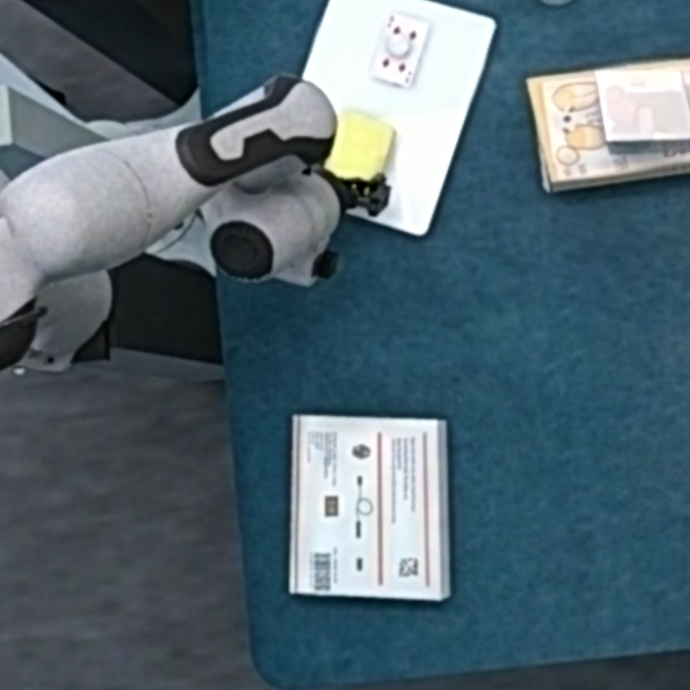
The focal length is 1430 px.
The spot at pixel <18, 292> sits one hundred twenty-four centimetres from the camera.
Ranking the spot at pixel <44, 72> and the clear plastic box at <642, 113> by depth, the farther comes out as the spot at pixel <44, 72>.
The playing card at <406, 69> appears at a camera distance of one hundred eighty centimetres.
Looking through the camera, the spot at pixel <138, 36> is about two hundred twenty-one centimetres away.
Of the spot at pixel <159, 605> and the spot at pixel <66, 331>, the lower depth value goes to the spot at pixel <66, 331>.
Depth comparison of the spot at pixel <99, 388> and the spot at pixel <27, 322>: the farther is the spot at pixel <99, 388>.
A string stretched from the spot at pixel <66, 331> to the spot at pixel <99, 388> would measure eighty-four centimetres.
